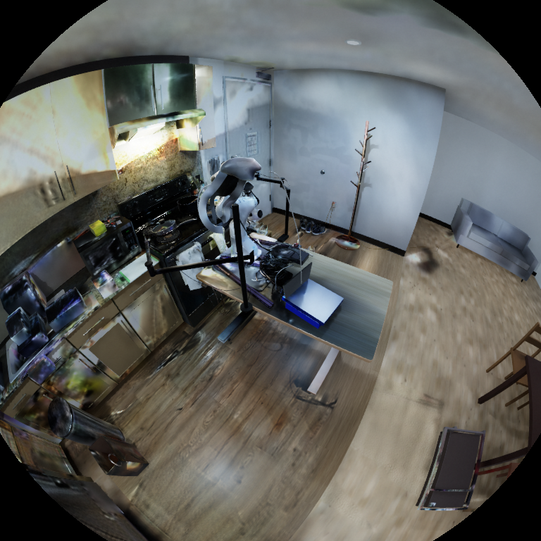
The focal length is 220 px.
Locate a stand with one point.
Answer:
(349, 242)

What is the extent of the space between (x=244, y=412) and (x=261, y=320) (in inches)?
35.23

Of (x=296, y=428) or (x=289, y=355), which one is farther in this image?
(x=289, y=355)

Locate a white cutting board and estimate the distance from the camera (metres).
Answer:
[126, 272], 1.288 metres

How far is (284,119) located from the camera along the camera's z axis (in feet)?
8.789

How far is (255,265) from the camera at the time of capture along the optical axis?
1450mm

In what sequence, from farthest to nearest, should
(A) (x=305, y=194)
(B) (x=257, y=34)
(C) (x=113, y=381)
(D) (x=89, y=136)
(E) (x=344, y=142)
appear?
(A) (x=305, y=194) → (E) (x=344, y=142) → (C) (x=113, y=381) → (B) (x=257, y=34) → (D) (x=89, y=136)

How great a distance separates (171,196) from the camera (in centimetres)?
181.5

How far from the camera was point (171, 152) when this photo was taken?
5.564ft

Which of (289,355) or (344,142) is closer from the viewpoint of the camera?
(289,355)

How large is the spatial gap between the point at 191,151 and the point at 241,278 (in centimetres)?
165.1

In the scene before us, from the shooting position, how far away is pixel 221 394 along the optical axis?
1.493 meters

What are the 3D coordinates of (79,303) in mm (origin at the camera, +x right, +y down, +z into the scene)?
(-1154, 198, 950)

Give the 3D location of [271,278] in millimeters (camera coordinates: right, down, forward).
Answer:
(6, 50, 1333)

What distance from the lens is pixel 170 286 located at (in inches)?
64.89

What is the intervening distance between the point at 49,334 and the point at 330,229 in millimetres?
3755

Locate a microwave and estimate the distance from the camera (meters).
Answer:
(114, 244), 1.221 meters

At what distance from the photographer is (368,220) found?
114.62 inches

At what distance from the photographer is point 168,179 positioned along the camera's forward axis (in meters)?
1.811

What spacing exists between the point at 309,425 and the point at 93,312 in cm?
168.4
